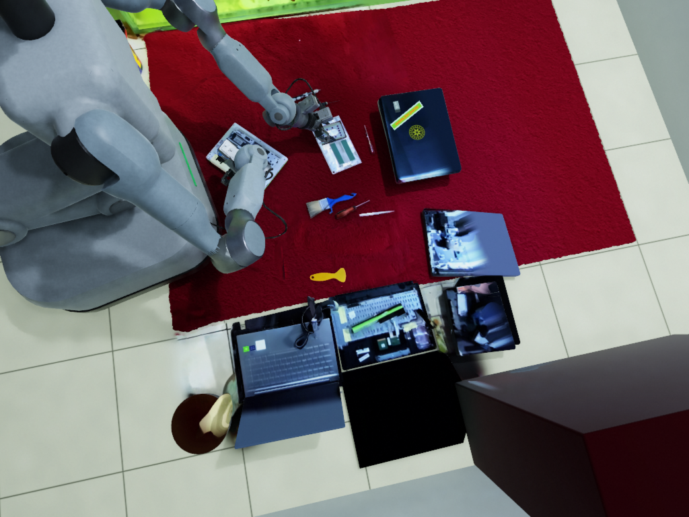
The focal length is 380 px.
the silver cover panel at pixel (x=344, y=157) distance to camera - 147 cm.
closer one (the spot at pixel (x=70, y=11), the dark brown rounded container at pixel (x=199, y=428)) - The spot at pixel (x=70, y=11).
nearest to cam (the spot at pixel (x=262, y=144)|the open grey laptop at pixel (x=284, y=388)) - The open grey laptop at pixel (x=284, y=388).
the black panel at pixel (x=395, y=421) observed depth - 129 cm.
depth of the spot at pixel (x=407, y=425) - 129 cm.
